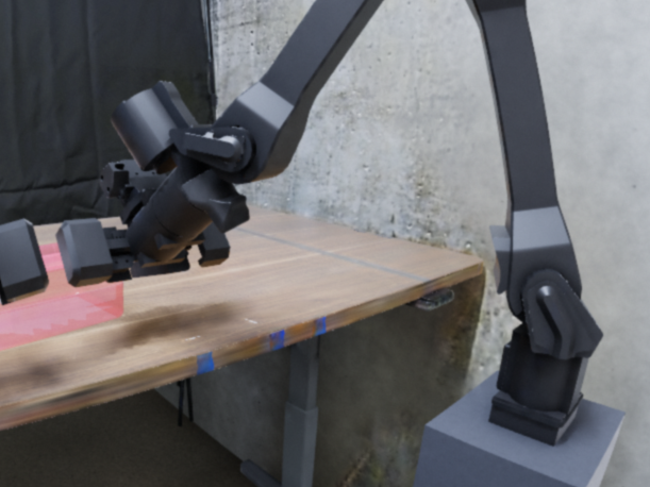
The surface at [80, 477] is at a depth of 56.1in.
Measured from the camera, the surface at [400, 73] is 41.2in away.
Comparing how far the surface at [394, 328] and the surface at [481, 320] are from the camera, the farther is the surface at [394, 328].
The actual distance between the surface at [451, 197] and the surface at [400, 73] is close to 11.1in.
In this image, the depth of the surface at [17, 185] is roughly 41.4in.
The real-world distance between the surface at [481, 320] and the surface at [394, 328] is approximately 8.7in.
